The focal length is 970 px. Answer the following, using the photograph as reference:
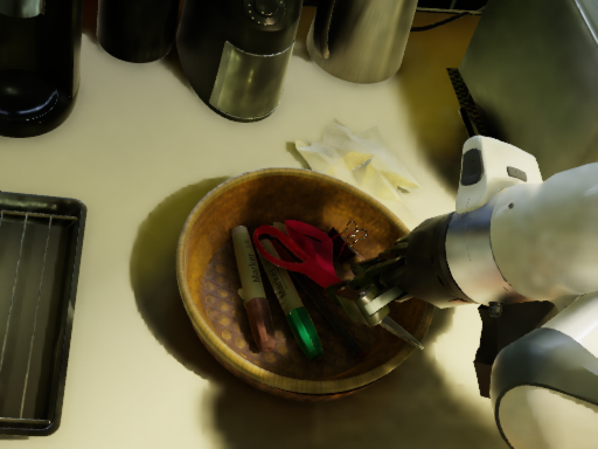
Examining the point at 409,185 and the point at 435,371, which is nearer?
the point at 435,371

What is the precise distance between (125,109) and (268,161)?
16.8 centimetres

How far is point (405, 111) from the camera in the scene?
1159 millimetres

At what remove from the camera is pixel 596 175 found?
640 mm

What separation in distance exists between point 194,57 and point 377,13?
0.21m

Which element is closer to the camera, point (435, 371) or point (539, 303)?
point (539, 303)

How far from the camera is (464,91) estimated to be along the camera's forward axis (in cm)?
120.3

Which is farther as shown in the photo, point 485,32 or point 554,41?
point 485,32

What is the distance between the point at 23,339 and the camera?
86.5cm

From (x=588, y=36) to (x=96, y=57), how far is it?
54.2cm

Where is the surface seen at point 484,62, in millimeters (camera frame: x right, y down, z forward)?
(213, -187, 1120)

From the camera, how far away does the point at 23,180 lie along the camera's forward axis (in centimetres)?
97.9

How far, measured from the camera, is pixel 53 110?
3.339 ft

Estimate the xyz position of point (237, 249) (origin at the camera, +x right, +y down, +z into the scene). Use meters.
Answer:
(-0.060, 0.025, 0.948)

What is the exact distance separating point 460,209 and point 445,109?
0.46 meters

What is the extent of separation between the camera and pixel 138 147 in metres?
1.04

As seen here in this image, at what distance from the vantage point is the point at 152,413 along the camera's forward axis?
846mm

